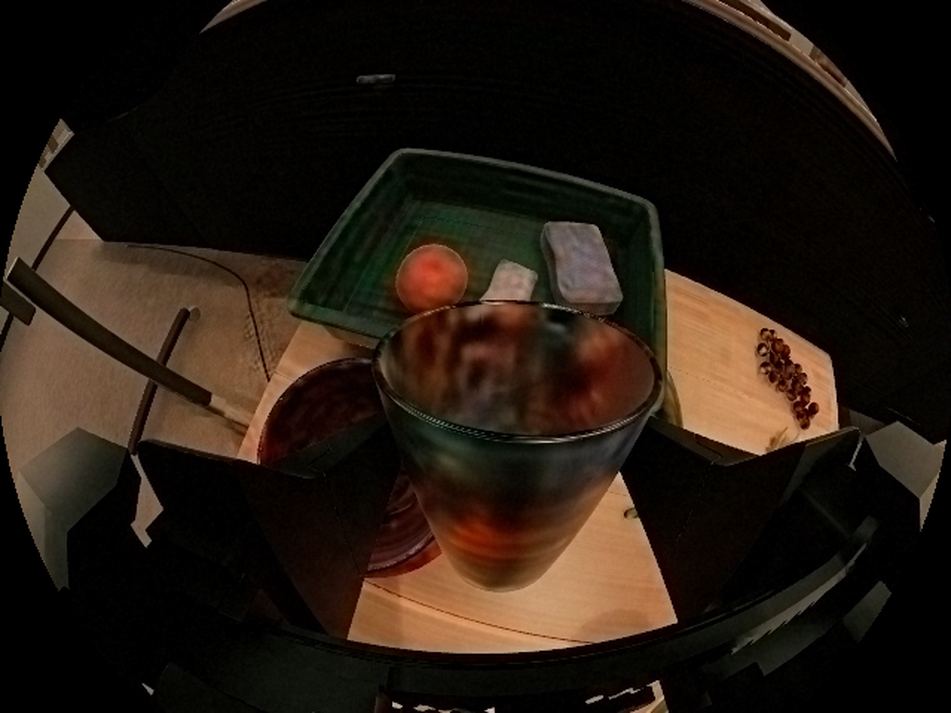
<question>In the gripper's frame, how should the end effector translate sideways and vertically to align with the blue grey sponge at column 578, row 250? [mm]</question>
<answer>101 millimeters right, then 60 millimeters up.</answer>
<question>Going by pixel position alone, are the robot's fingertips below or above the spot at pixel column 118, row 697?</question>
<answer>Above.</answer>
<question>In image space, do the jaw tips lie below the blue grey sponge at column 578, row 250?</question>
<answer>Yes.</answer>
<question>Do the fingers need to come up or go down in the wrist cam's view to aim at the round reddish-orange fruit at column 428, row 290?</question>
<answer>Up.</answer>
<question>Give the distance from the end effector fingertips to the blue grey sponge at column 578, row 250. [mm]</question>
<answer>286 millimeters.</answer>
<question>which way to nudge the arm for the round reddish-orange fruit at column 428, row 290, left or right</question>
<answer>Left.</answer>
